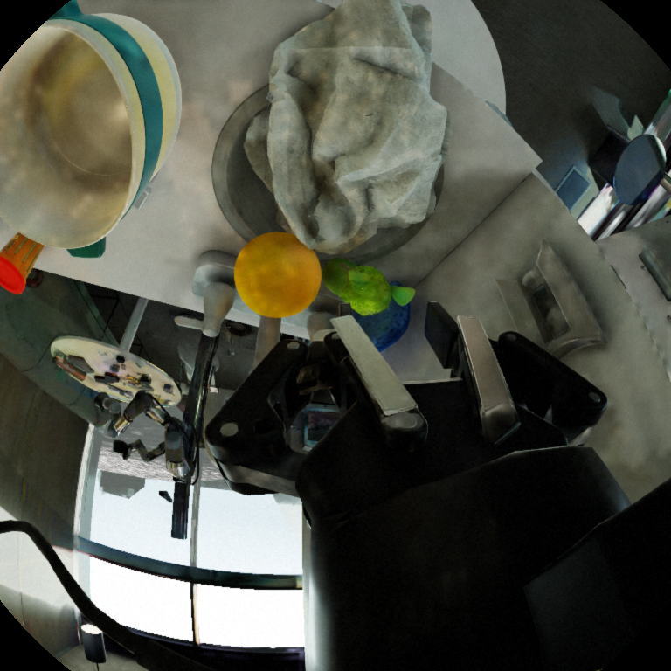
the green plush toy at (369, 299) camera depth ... 20.7 centimeters
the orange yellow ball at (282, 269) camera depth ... 18.2 centimeters
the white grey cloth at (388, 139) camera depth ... 11.8 centimeters
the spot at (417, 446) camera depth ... 6.7 centimeters
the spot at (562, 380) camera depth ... 8.5 centimeters
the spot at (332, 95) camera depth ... 11.6 centimeters
